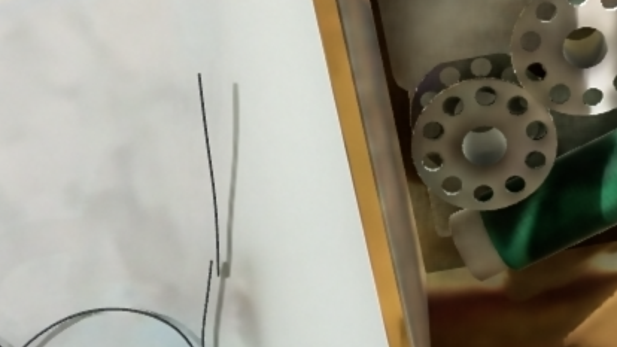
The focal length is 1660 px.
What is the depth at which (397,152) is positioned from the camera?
0.243 meters

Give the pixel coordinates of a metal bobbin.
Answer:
(573, 72)

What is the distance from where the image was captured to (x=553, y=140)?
0.235 metres

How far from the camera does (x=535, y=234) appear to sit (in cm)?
24.0

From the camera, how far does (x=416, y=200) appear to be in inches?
10.03

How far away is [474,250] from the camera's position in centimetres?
24.3

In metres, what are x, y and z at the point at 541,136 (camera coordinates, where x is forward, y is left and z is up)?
(0.246, -0.035, 0.005)

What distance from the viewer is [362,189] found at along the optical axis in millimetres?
200

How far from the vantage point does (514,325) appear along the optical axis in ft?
0.792

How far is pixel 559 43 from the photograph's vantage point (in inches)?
8.98

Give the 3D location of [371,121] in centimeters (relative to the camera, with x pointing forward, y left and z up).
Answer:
(20.6, -0.8, 0.6)
